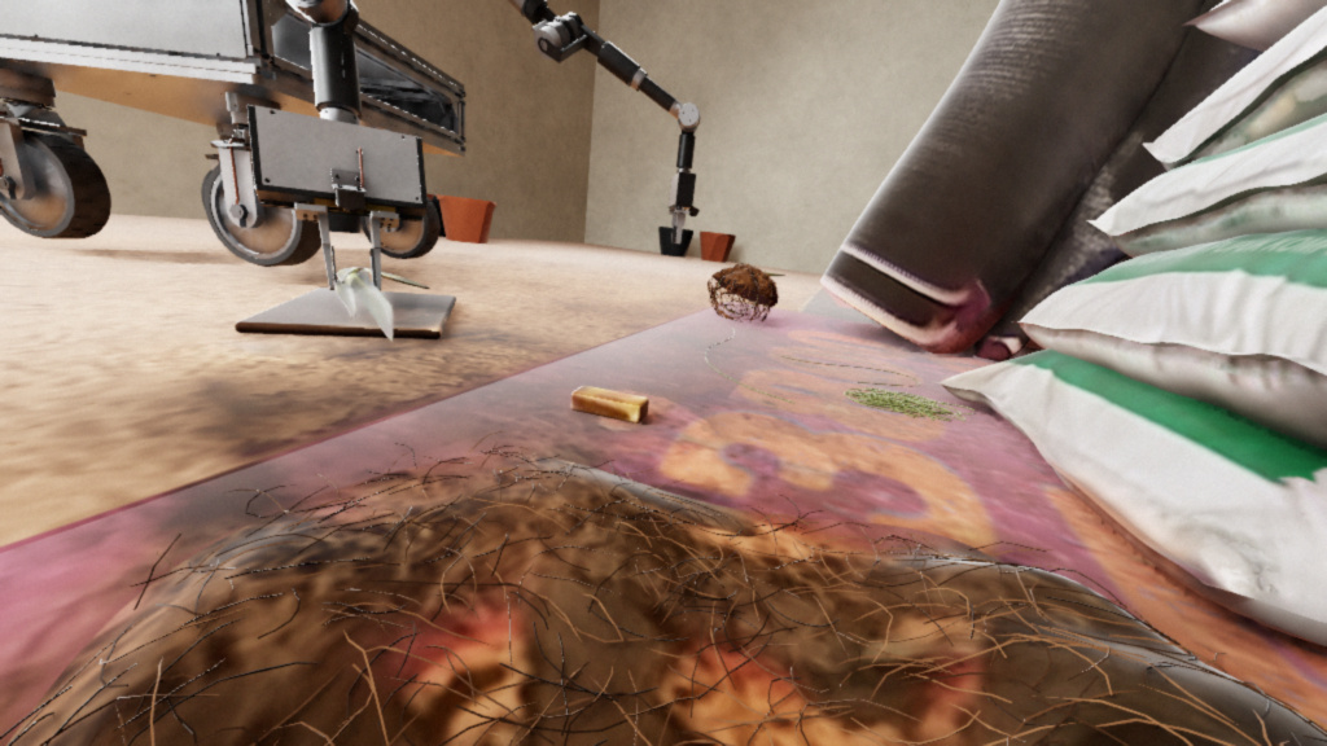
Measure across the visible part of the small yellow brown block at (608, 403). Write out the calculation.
Actual size ~ 5.5 cm
Endpoints: (571, 396), (647, 411)
Apparent size = sqrt((647 - 571)**2 + (411 - 396)**2) = 77 px
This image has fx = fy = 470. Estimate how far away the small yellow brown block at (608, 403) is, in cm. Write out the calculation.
Depth = focal length * actual size / apparent size = 470 * 5.5 / 77 = 33.6 cm
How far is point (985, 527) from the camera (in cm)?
24.8
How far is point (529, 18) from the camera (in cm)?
110.2
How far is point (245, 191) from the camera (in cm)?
64.2
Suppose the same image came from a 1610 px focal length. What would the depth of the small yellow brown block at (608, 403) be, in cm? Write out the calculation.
Depth = focal length * actual size / apparent size = 1610 * 5.5 / 77 = 115.0 cm
